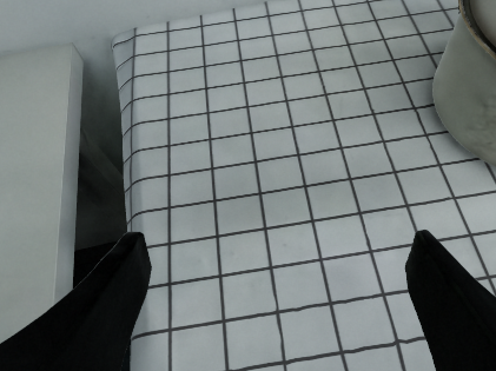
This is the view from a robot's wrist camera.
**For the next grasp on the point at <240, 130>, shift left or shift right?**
Hmm, left.

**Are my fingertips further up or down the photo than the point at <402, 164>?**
The fingertips are further down in the photo.

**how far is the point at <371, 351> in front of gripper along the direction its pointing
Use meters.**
0.070 meters ahead.

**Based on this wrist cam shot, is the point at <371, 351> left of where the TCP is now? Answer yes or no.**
No

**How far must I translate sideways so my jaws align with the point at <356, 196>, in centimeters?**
Probably 8.1 centimeters right.

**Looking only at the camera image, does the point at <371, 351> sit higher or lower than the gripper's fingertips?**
In the camera image, the point at <371, 351> appears lower than the gripper's fingertips.

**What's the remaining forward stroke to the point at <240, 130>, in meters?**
The point at <240, 130>: 0.282 meters.

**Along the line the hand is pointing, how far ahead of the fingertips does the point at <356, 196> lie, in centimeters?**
Close to 19.8 centimeters.

